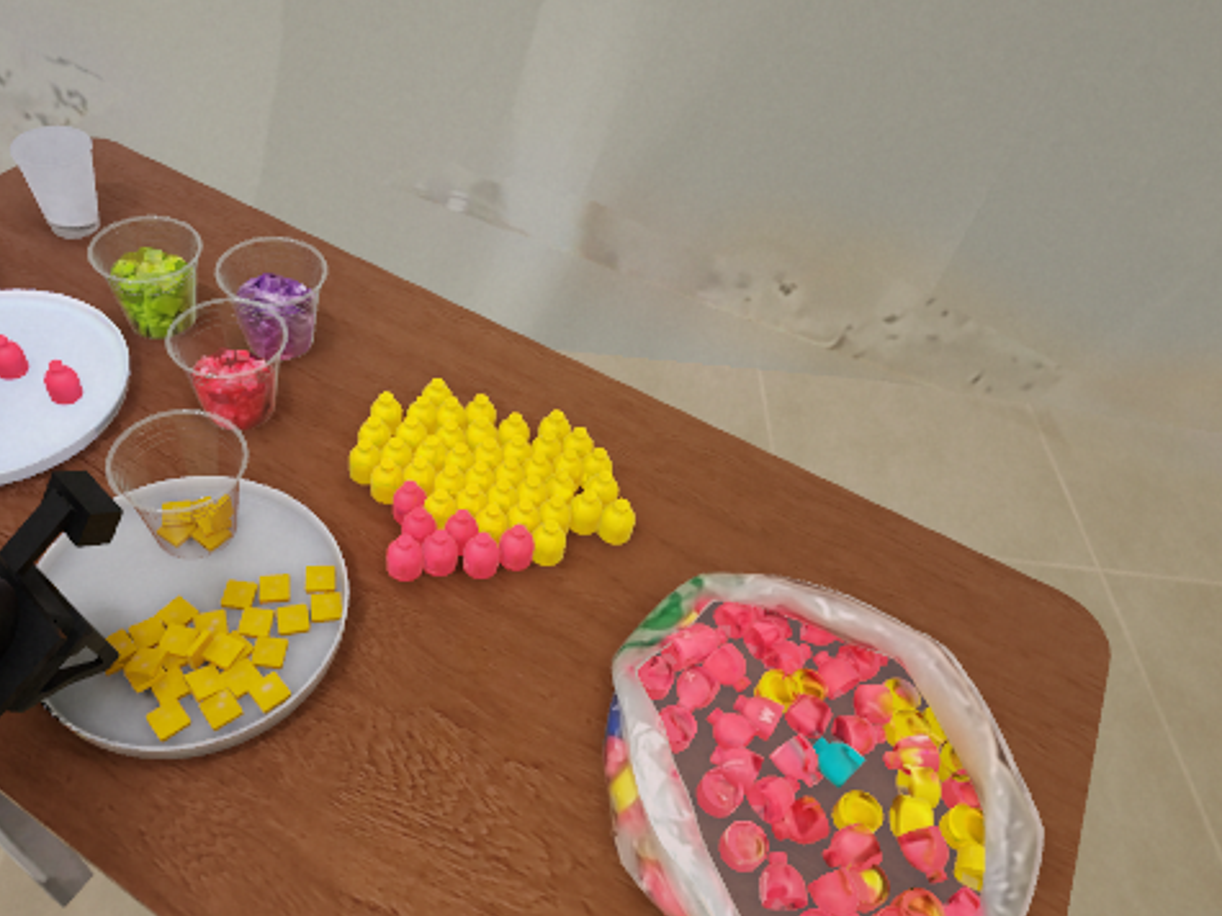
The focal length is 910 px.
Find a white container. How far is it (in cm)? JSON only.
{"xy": [42, 158], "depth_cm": 93.9}
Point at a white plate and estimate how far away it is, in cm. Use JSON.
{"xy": [271, 521], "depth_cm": 73.3}
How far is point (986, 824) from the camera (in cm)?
59.3
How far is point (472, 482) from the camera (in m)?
0.754
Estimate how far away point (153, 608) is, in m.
0.674
